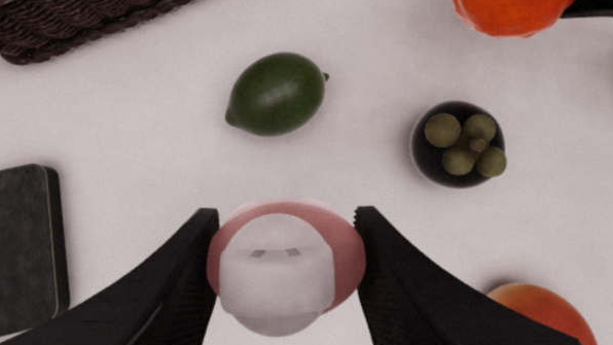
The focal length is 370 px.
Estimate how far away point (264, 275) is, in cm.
7.6
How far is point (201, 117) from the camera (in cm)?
29.6
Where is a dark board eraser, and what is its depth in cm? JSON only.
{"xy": [24, 297], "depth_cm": 24.3}
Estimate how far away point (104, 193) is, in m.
0.28
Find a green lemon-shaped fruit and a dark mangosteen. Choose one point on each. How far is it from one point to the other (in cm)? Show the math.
Green lemon-shaped fruit: pixel (279, 81), depth ≈ 24.0 cm
Dark mangosteen: pixel (436, 143), depth ≈ 23.8 cm
Difference in the image plane ≈ 11.0 cm
Depth difference = 24.0 − 23.8 = 0.2 cm
Distance = √(difference in the image plane² + depth difference²) = √(11.0² + 0.2²) = 11.0 cm
